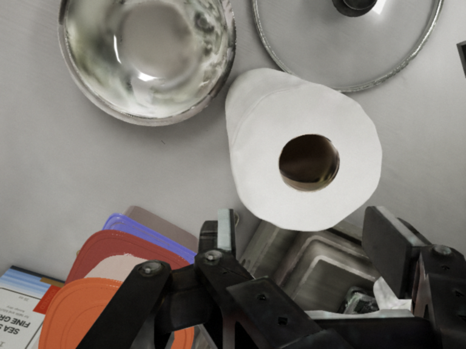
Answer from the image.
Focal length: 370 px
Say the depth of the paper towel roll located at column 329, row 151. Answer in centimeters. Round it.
28cm
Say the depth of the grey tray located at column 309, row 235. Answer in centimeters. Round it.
49cm
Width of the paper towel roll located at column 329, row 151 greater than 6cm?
yep
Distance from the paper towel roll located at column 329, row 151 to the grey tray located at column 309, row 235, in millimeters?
238mm
